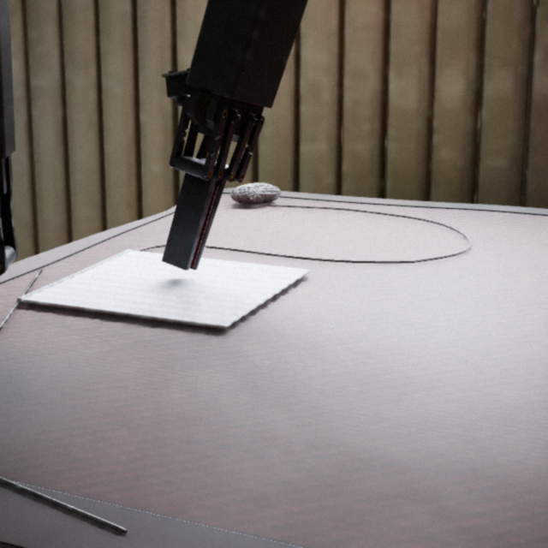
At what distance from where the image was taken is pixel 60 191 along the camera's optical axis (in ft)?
5.181

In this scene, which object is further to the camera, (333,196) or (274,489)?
(333,196)

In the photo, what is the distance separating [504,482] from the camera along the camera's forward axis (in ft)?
1.810

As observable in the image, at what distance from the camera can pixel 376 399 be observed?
0.658 metres

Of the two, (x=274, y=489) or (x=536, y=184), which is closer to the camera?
(x=274, y=489)

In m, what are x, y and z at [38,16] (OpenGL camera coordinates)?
(-0.321, 0.351, -1.526)

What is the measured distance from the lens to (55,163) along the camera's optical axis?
1.570m

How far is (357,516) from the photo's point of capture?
517 millimetres

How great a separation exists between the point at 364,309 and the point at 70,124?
82.8 centimetres

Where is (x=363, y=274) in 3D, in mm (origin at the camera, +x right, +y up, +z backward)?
(74, 0, -929)

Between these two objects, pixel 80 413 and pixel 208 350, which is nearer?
pixel 80 413

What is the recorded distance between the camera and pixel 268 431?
2.007 feet

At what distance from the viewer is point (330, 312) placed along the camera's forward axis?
826mm

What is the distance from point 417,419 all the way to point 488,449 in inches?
2.01

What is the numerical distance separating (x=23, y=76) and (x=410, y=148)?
564 mm

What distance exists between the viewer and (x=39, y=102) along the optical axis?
155.7cm

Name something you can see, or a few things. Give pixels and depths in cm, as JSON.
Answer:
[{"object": "white knitted fabric", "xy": [193, 296], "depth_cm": 84.4}, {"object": "small white yarn ball", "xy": [253, 197], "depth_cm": 118.5}, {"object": "grey metal knitting needle", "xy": [33, 493], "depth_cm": 53.3}]

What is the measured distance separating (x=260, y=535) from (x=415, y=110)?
92.7 centimetres
